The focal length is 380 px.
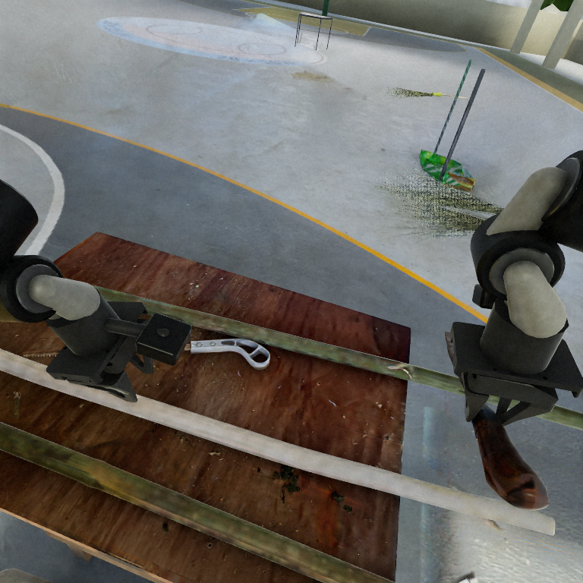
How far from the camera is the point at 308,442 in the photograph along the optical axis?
522 mm

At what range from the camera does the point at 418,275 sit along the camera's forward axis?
2149 millimetres

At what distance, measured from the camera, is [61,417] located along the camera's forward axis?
19.53 inches

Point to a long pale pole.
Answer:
(272, 446)

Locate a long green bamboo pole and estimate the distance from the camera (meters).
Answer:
(269, 339), 0.628 meters

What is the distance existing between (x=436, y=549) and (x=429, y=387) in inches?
23.20

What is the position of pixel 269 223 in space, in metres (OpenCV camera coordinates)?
(-0.138, -0.420, 2.349)

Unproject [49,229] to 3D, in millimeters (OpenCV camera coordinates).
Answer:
(-1247, -319, 1961)

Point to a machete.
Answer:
[506, 470]

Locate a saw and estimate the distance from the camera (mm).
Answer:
[195, 349], 604 mm

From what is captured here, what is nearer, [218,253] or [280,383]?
[280,383]

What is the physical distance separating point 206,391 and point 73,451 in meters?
0.179

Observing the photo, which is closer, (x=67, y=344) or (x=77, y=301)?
(x=77, y=301)

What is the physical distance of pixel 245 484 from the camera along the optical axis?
1.532ft

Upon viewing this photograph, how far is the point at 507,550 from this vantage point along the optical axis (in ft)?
3.617

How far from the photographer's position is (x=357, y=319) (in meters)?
0.735

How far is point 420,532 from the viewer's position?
110.5 centimetres

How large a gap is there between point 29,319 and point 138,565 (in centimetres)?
27.4

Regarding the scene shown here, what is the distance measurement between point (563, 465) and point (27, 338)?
165.9 cm

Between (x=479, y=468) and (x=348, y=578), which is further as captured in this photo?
(x=479, y=468)

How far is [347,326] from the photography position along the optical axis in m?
0.715
